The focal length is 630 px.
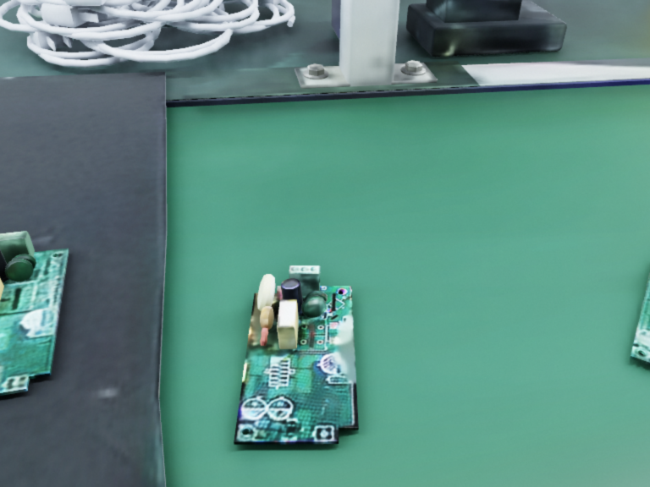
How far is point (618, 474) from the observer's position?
8.76 inches

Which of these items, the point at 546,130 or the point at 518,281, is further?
the point at 546,130

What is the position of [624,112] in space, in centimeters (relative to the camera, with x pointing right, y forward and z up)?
(23.2, 47.5, 10.2)

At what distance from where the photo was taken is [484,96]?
1.615ft

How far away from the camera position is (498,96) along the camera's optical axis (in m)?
0.493

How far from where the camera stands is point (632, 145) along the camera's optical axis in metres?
0.430

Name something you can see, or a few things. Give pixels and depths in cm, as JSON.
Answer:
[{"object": "green circuit board", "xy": [310, 367], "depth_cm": 25.8}]

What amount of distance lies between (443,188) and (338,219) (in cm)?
7.4

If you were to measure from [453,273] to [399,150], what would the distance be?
0.131 m

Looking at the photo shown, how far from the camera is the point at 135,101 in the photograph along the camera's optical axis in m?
0.453

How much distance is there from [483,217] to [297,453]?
18.5 centimetres

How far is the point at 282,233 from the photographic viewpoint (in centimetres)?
34.0

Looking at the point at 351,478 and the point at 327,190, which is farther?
the point at 327,190

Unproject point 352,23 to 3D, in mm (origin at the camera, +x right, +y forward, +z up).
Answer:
(20, 461, 162)

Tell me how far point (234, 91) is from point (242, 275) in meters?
0.213

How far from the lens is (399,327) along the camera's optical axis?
0.927 feet

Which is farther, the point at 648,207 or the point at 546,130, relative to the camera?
the point at 546,130

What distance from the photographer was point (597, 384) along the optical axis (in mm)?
256
